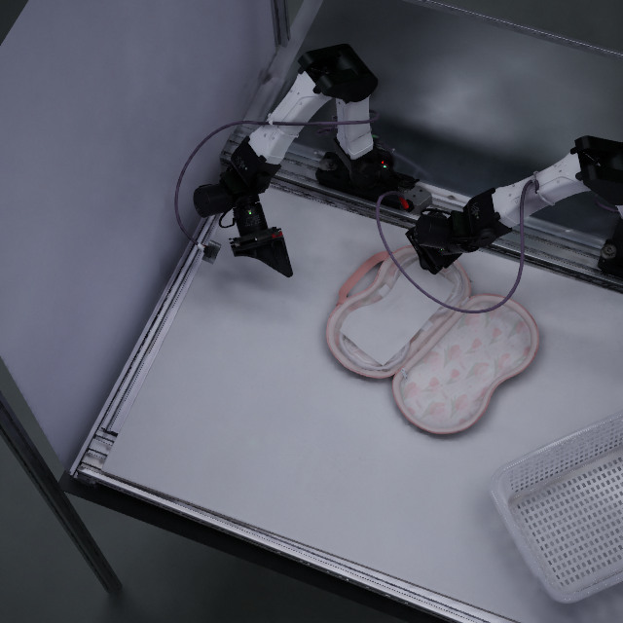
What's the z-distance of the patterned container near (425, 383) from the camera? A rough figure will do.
The camera is 8 ft from the patterned container near (425, 383).

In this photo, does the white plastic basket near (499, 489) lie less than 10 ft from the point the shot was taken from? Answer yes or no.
Yes

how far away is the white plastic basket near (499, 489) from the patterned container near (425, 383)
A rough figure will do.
It's about 1 ft.

